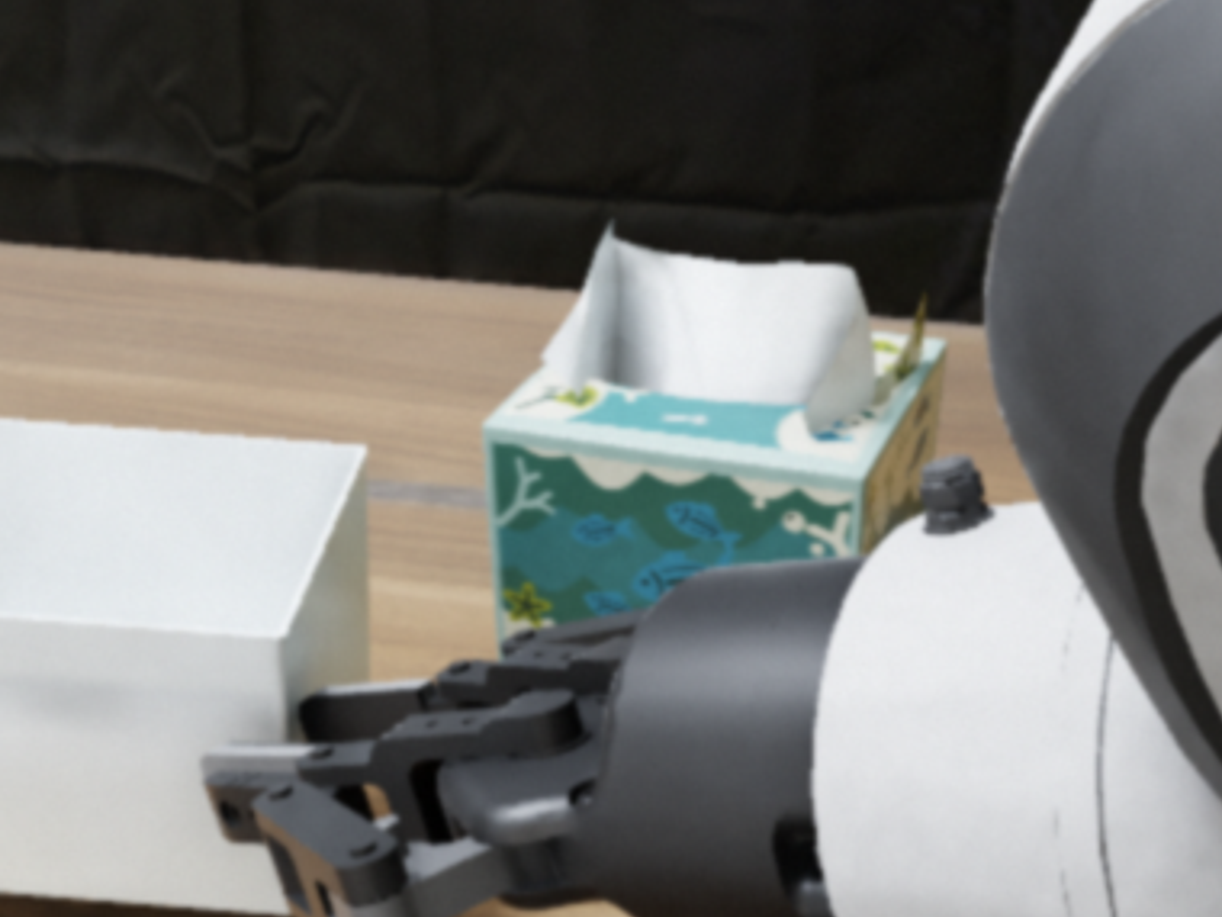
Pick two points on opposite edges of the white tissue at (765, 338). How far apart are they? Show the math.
Physical size: about 8.7 cm
Edge pixels: (576, 307), (874, 357)
Apparent size = sqrt((874 - 576)^2 + (357 - 307)^2) = 302 px
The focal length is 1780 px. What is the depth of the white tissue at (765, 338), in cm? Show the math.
Distance = focal length * physical size / apparent size = 1780 * 8.7 / 302 = 51.3 cm
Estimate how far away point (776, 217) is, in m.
0.932
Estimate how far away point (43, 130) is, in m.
1.001
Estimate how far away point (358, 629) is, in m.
0.501
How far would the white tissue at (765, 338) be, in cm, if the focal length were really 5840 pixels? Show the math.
Distance = focal length * physical size / apparent size = 5840 * 8.7 / 302 = 168.2 cm
